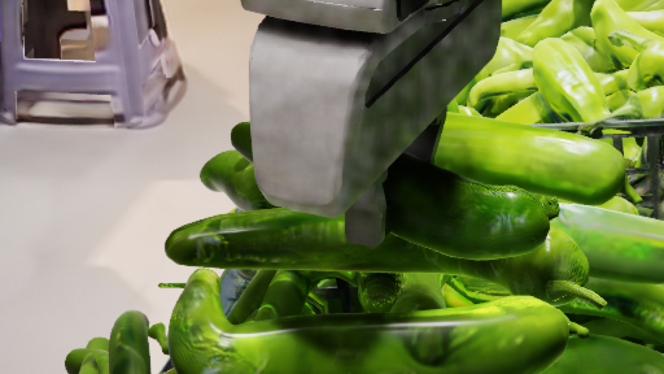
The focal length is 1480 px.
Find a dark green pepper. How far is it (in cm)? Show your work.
Position in the image: (471, 212)
Endpoints: (453, 257), (476, 180)
Apparent span = √((476 − 453)² + (257 − 180)²) = 80 px
True span ≈ 3.6 cm
Distance from the camera = focal length × true span ÷ apparent span = 1480 × 3.6 ÷ 80 = 66.6 cm
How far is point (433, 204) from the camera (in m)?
0.664
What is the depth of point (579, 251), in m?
0.706
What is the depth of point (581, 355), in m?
0.786
